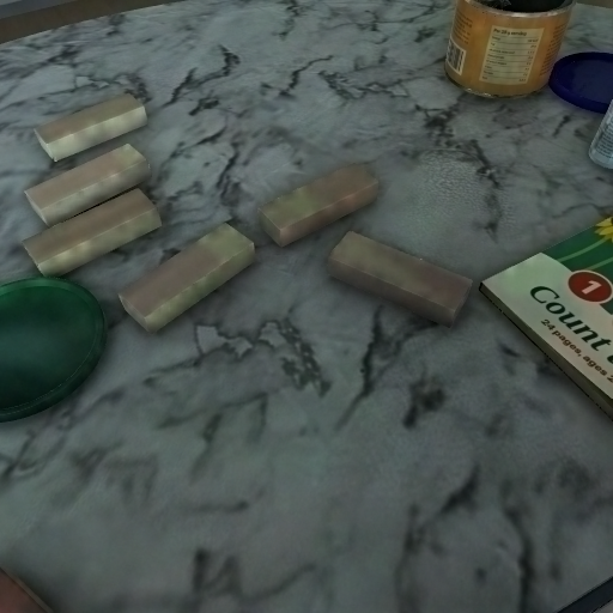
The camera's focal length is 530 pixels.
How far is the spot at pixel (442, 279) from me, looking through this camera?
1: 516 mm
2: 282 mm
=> 2
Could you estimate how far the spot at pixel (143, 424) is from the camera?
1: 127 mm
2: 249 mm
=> 2
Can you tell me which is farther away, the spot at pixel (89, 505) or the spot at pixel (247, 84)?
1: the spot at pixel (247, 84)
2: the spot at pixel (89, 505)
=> 1
